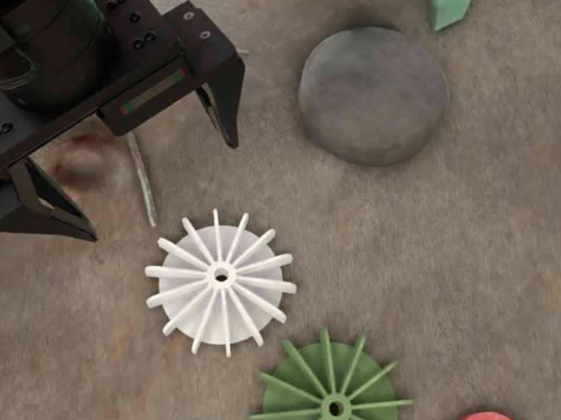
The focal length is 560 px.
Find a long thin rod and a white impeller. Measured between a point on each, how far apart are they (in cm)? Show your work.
Long thin rod: at (146, 191), depth ≈ 41.5 cm
White impeller: at (214, 310), depth ≈ 38.8 cm
Difference across the image ≈ 10.1 cm
Depth difference = 41.5 − 38.8 = 2.7 cm
Straight-line distance = √(difference across the image² + depth difference²) = √(10.1² + 2.7²) = 10.5 cm
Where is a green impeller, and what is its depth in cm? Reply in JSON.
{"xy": [366, 403], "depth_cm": 36.7}
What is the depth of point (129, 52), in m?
0.25
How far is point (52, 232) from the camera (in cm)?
29.8
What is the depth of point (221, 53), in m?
0.27
